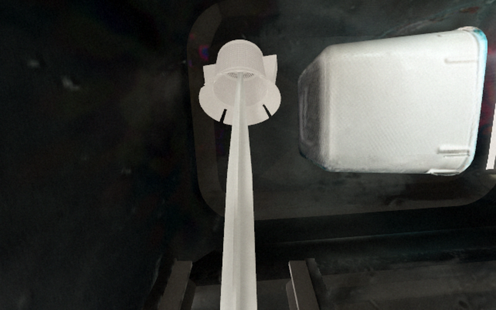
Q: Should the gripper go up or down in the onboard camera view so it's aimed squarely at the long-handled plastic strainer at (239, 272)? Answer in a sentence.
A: For the jaws to point directly at the long-handled plastic strainer at (239, 272), the camera frame direction is down.
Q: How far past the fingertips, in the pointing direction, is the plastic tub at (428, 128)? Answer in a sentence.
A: The along-axis distance from the fingertips to the plastic tub at (428, 128) works out to 9.0 cm.
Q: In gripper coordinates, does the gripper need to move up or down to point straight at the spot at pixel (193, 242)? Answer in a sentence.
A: In the gripper's own frame, the vertical direction toward the spot at pixel (193, 242) is down.
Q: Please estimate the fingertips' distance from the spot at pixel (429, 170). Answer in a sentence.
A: From the end effector fingertips to the spot at pixel (429, 170) it is 18.4 cm.
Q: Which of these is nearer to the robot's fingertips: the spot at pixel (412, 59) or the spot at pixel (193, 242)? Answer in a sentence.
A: The jaws are nearer to one of the spot at pixel (412, 59) and the spot at pixel (193, 242), namely the spot at pixel (193, 242).
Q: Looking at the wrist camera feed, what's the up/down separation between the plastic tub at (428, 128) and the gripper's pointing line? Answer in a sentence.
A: On the wrist cam picture, the plastic tub at (428, 128) is away from where the fingers aim, vertically, by 4.5 cm up.
